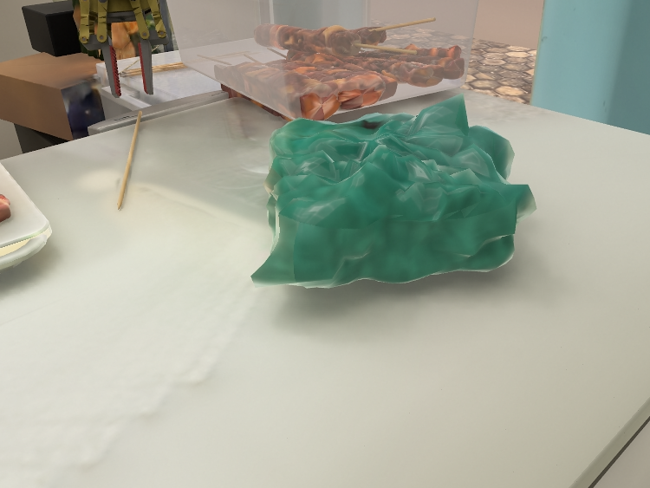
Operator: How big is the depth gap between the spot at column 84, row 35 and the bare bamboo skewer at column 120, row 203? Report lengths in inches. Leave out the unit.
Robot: 5.3
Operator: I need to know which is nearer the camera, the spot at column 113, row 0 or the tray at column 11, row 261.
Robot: tray at column 11, row 261
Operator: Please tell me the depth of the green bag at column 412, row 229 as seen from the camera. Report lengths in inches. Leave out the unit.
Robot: 16.5
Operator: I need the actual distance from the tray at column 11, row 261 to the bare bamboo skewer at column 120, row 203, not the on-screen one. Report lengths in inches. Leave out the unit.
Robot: 5.3
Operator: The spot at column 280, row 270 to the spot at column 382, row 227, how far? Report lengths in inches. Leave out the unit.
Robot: 3.0
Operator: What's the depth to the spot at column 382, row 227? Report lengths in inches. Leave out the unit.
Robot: 16.3
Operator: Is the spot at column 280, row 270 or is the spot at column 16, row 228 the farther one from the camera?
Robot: spot at column 16, row 228
